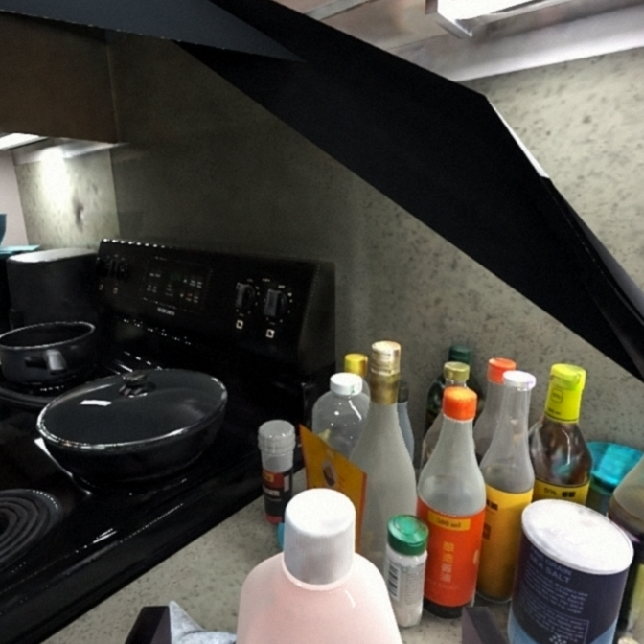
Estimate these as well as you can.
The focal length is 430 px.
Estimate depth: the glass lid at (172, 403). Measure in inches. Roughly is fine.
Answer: Looks like 25in.
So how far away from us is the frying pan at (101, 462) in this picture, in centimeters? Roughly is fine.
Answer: That's 54cm.
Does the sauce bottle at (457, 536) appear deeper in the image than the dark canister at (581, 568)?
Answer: Yep.
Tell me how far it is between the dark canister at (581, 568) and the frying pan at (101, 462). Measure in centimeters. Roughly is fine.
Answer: roughly 53cm
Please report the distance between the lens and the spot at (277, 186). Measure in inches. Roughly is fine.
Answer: Close to 31in.
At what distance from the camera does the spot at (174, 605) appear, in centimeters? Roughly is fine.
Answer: The depth is 43cm.
